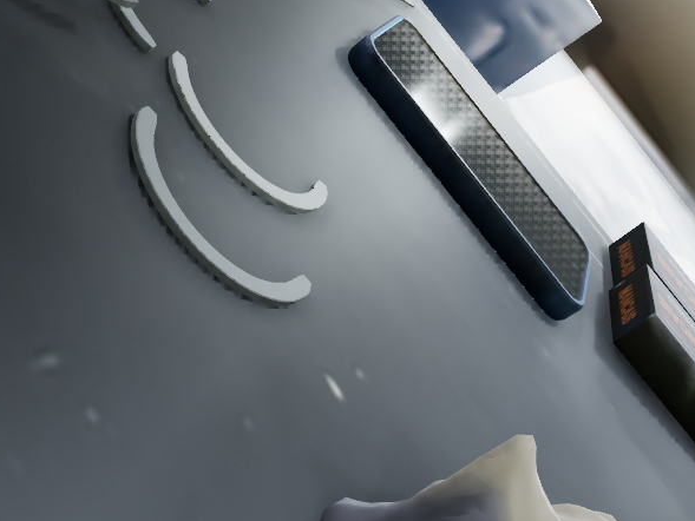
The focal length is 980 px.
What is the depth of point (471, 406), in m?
0.33
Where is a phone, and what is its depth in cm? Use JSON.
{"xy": [418, 74], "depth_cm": 46.2}
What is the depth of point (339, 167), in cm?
36.5
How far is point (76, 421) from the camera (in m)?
0.19
